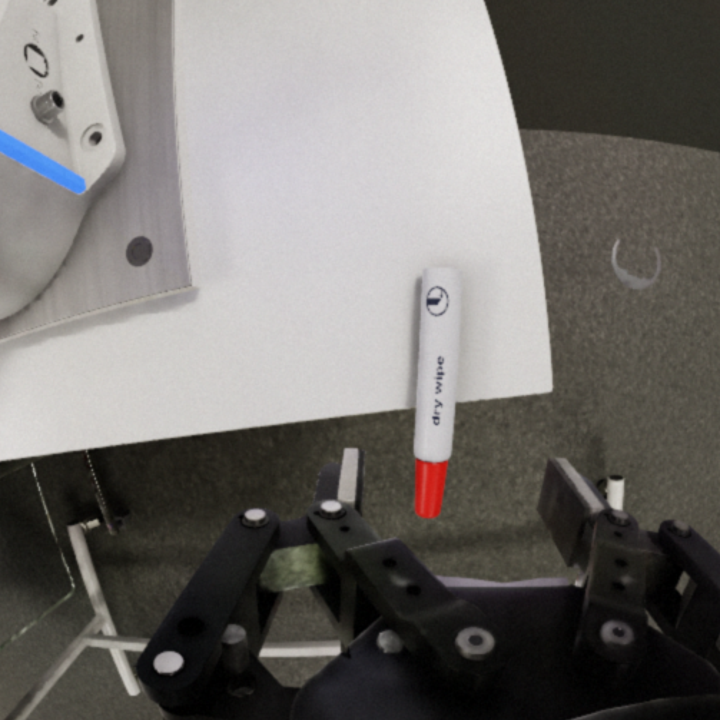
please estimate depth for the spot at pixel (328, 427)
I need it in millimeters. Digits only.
999
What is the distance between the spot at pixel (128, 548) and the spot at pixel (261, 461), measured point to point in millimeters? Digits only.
456
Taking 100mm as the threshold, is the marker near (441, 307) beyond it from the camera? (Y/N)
Y
